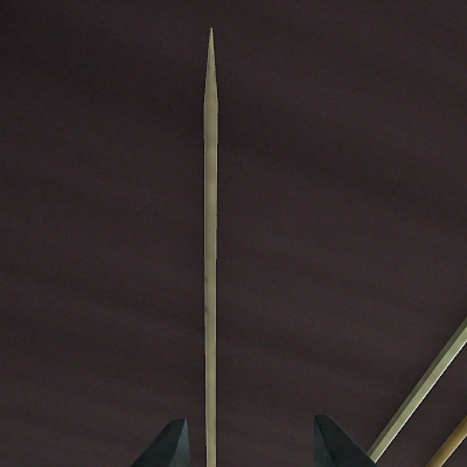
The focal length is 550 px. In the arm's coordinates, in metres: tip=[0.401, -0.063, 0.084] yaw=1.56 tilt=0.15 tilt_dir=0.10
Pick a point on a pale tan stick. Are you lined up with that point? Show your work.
Pale tan stick: at (210, 104)
Spot straight below the gripper: (244, 302)
Error right in the image ≈ -0.006 m
Error up in the image ≈ 0.058 m
Image right, in the arm's axes = (cos(yaw), sin(yaw)) = (cos(1.56), sin(1.56)) = (0.011, 1.000)
Image up, in the arm's axes = (-sin(yaw), cos(yaw)) = (-1.000, 0.011)
Move = error right × image right + error up × image up = -0.006 × (0.011, 1.000) + 0.058 × (-1.000, 0.011) = (-0.058, -0.005) m
Target = tip + move = (0.401, -0.063) + (-0.058, -0.005) = (0.343, -0.068) m
Length of the move = √((-0.058)² + (-0.005)²) = 0.058 m
Lined up (within 0.02 m)? 0.058 ≥ 0.02, so no
